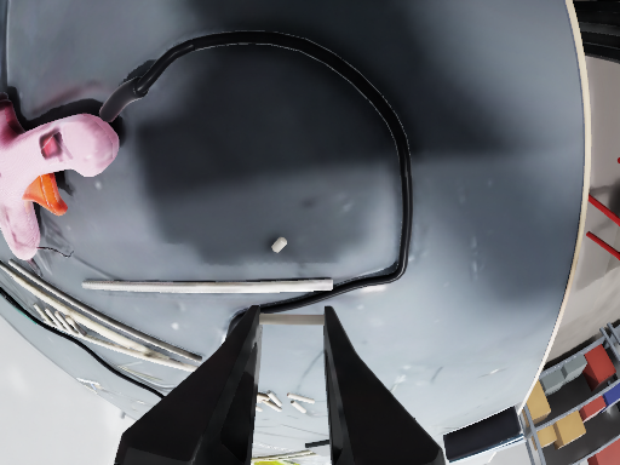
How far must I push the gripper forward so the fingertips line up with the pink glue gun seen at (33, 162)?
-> 1 cm
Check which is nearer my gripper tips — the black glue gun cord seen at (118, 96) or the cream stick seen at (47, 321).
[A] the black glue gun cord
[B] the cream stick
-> A
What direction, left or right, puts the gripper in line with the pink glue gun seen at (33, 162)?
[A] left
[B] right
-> A
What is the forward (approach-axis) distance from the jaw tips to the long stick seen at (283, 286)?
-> 3 cm
